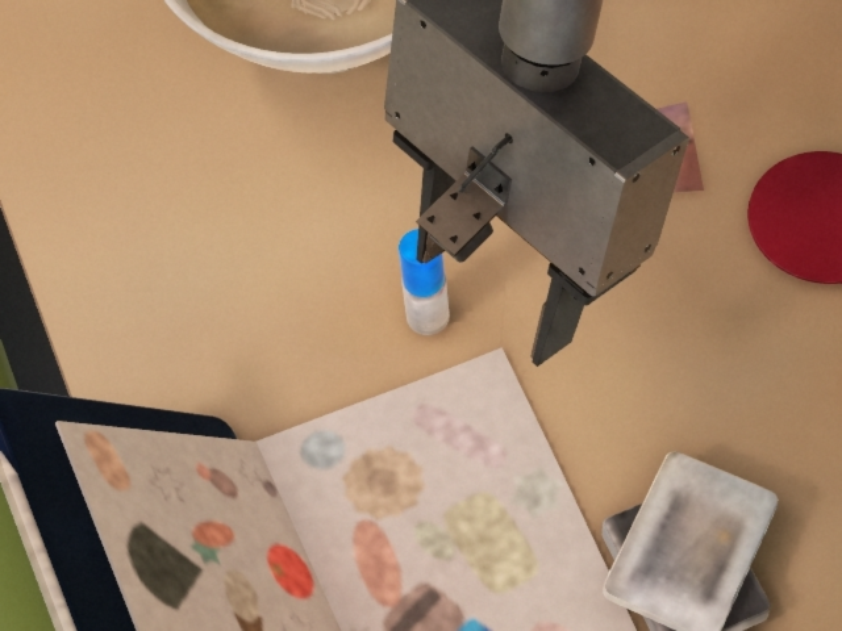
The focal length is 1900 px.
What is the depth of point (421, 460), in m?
1.081
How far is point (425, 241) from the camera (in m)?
1.004
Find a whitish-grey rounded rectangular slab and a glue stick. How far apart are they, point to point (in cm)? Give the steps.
Whitish-grey rounded rectangular slab: pixel (683, 538), depth ≈ 102.4 cm
Glue stick: pixel (429, 322), depth ≈ 111.2 cm
Difference across the image ≈ 17.9 cm
Depth difference = 111.2 − 102.4 = 8.8 cm
Distance = √(difference across the image² + depth difference²) = √(17.9² + 8.8²) = 19.9 cm
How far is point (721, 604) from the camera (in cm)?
100.5
